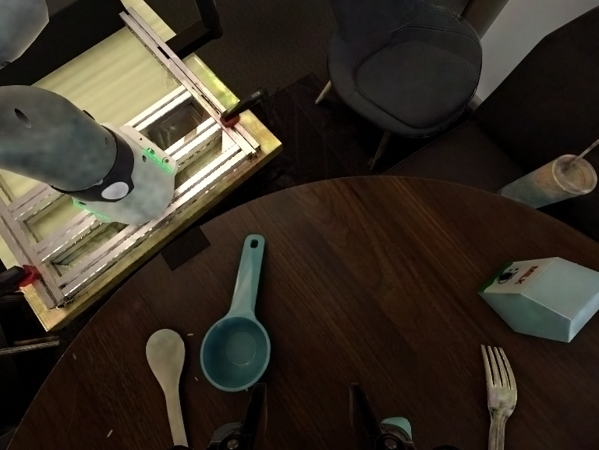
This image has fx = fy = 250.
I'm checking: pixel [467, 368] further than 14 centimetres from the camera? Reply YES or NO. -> YES
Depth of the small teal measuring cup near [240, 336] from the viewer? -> 25.4 centimetres
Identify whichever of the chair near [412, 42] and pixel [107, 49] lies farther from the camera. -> the chair near [412, 42]
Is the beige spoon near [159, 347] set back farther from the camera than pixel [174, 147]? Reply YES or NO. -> NO
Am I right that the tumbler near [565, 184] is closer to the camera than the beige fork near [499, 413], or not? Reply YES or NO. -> NO
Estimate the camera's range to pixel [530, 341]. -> 25.6 centimetres
